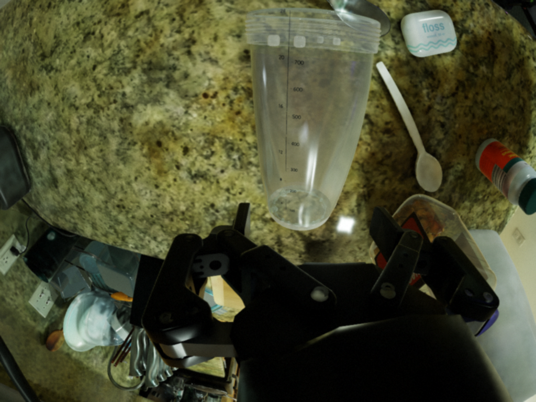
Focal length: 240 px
vertical aim offset for the supplement bottle seen at (x=507, y=174), gripper frame (cm): 3.4 up
pixel (x=93, y=60) offset from the jaw tips along pointing direction (cm): 9.4
lateral move to align with the white spoon seen at (x=429, y=177) (cm): 16.8 to the right
